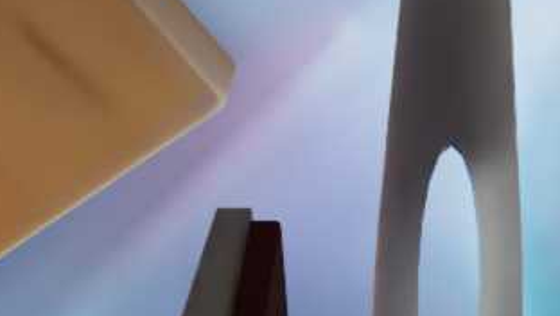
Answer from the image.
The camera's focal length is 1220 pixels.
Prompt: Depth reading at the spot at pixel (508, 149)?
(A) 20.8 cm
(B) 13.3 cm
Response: B

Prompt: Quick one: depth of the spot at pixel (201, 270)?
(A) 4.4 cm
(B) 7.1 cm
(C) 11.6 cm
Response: C

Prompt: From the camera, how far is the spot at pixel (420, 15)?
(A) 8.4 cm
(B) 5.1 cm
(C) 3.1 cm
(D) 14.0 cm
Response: D

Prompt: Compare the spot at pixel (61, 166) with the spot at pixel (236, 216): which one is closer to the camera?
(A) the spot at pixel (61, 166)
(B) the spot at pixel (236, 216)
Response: B

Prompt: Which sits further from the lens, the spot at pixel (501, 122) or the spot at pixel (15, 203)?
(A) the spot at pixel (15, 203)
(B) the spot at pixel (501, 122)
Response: A

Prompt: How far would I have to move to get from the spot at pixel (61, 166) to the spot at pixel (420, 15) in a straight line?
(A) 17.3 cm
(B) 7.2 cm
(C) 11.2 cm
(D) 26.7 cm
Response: A

